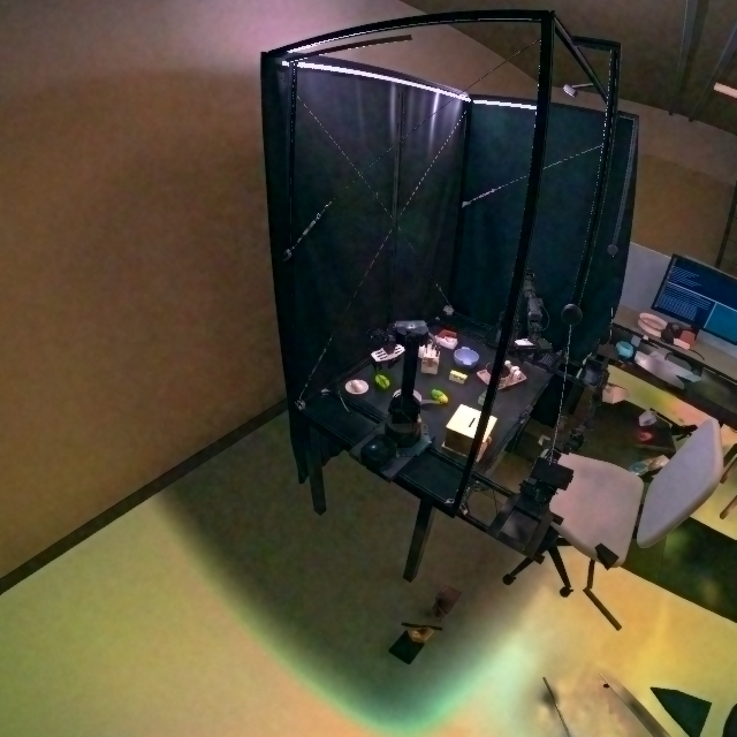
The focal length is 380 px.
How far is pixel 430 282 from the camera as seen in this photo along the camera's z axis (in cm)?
198.0

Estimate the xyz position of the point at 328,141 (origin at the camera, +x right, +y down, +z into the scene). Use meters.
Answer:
(-0.132, -0.754, 1.093)

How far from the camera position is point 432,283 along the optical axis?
6.578 feet

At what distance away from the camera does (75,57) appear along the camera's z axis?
2.521 feet

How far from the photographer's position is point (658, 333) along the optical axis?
167.1cm

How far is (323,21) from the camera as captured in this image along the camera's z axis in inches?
57.95

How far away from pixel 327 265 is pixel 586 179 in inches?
49.61

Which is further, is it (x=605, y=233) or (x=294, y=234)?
(x=605, y=233)

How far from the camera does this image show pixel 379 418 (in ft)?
4.77

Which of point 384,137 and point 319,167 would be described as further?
point 384,137

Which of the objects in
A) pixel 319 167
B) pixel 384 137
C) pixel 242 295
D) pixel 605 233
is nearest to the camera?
pixel 319 167

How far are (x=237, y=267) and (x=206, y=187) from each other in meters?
0.48

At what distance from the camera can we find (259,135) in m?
1.61

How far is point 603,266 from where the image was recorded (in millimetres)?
1549

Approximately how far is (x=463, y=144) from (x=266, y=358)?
170.6 centimetres

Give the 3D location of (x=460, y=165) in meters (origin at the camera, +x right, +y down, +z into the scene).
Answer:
(0.481, -1.068, 1.751)

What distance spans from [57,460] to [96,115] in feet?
5.16

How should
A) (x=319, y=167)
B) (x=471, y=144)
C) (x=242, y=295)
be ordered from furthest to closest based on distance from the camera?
1. (x=242, y=295)
2. (x=471, y=144)
3. (x=319, y=167)

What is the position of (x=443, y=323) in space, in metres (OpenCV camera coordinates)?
(0.429, -0.259, 2.111)

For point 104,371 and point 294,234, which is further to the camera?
point 104,371

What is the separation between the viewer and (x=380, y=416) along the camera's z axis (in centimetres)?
149.2

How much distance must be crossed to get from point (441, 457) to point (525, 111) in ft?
5.38

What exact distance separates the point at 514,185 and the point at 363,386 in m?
1.26
